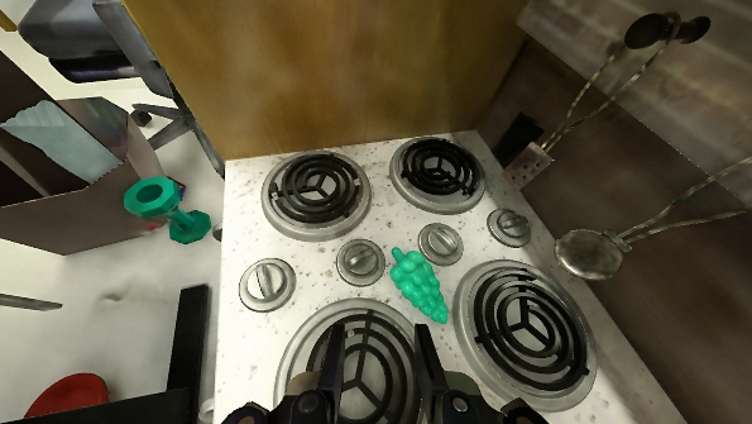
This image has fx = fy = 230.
Distance from the fingertips to the hob knob located at 263,284: 5.3 inches.
The hanging spatula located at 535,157 lies roughly 8.9 inches from the fingertips.
Between the hanging spoon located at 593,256 and the green toy located at 406,279, the end effector is closest to the green toy.
